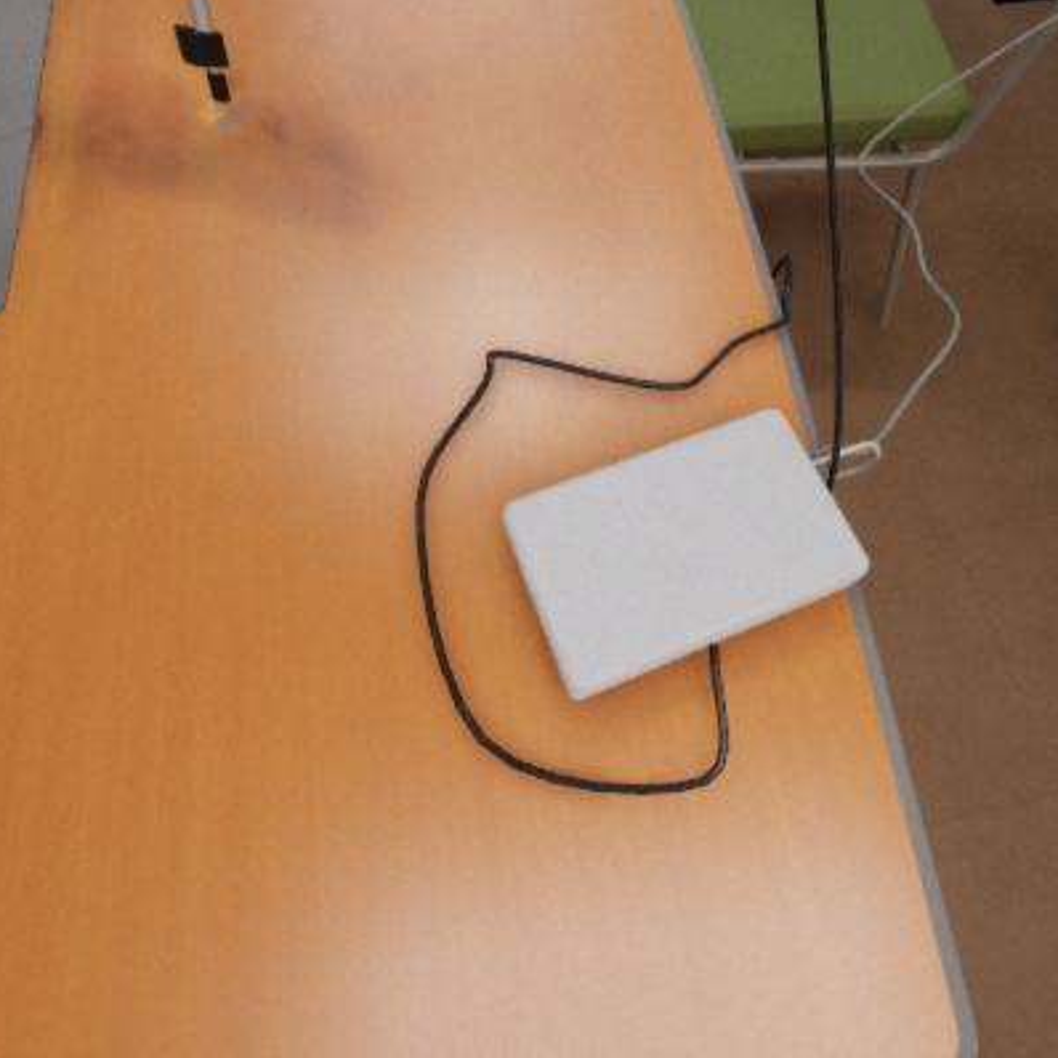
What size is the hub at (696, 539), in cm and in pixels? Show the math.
Physical span ≈ 14.7 cm
Opposite edges: (534, 604), (826, 488)
Span in pixels = √((826 - 534)² + (604 - 488)²) = 314 px
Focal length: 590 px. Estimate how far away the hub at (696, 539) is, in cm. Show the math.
Depth = focal length · physical span / span in pixels = 590 · 14.7 / 314 = 27.6 cm
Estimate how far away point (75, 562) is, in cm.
28.3
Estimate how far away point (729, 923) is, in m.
0.239
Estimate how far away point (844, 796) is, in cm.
25.6
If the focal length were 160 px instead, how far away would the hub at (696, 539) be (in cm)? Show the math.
Depth = focal length · physical span / span in pixels = 160 · 14.7 / 314 = 7.5 cm
